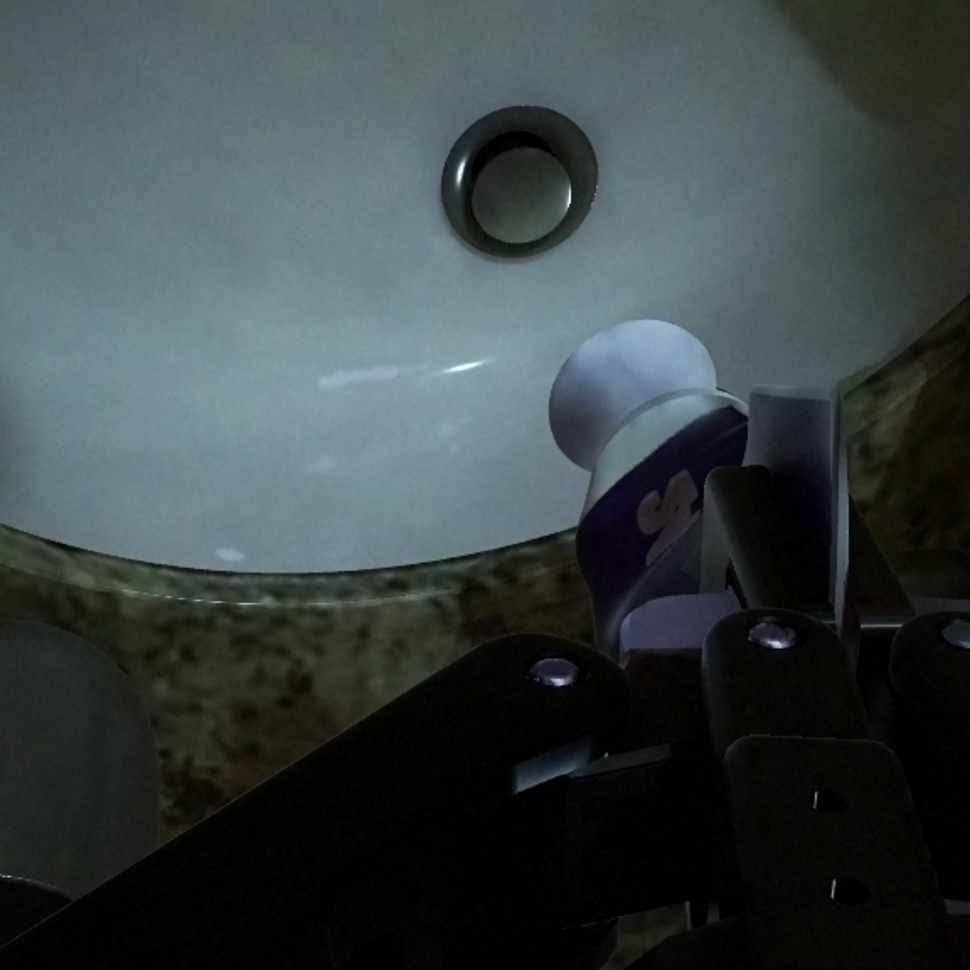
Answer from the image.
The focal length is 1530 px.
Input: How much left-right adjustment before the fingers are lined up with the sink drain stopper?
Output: left: 15 millimeters
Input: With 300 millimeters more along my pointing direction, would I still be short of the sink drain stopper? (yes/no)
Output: yes
